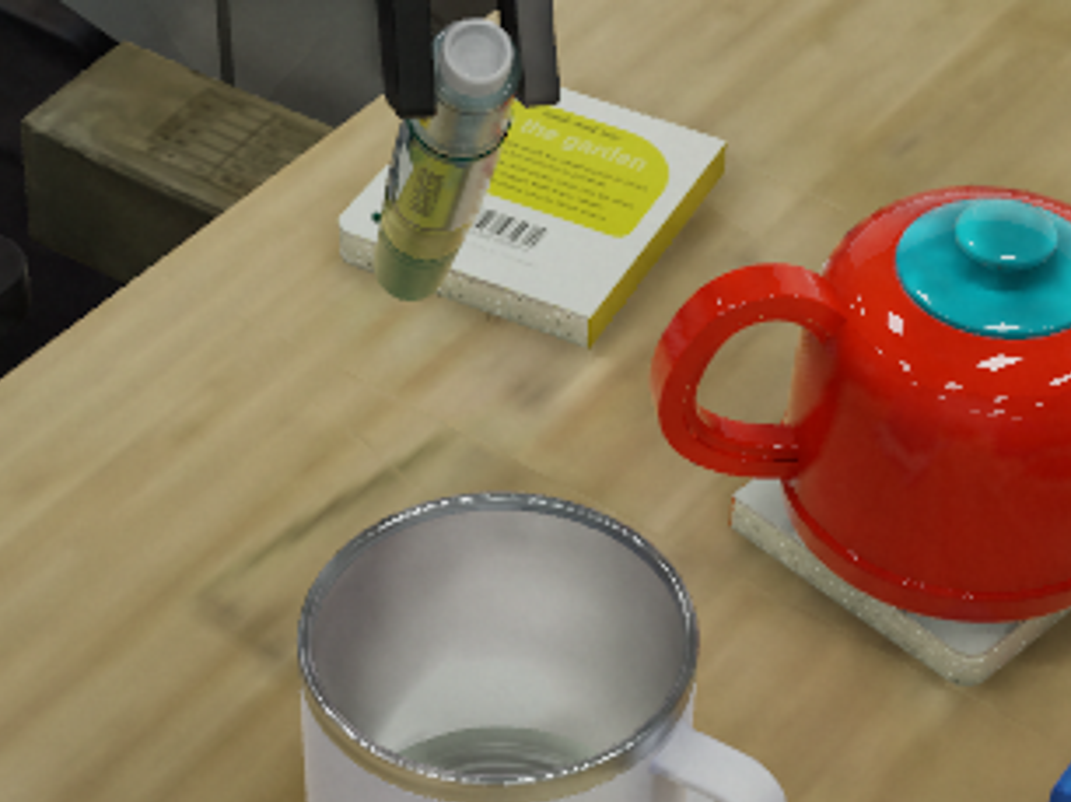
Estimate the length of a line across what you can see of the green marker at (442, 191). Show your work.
True size: about 1.9 cm
Edges: (389, 178), (482, 201)
Apparent size = sqrt((482 - 389)^2 + (201 - 178)^2) = 96 px
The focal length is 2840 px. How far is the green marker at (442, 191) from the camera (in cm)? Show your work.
Distance from the camera = focal length * true size / apparent size = 2840 * 1.9 / 96 = 56.2 cm
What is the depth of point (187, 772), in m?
0.740
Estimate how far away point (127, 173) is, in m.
2.129
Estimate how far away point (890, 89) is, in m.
0.977
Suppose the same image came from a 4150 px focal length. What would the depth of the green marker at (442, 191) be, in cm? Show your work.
Distance from the camera = focal length * true size / apparent size = 4150 * 1.9 / 96 = 82.1 cm
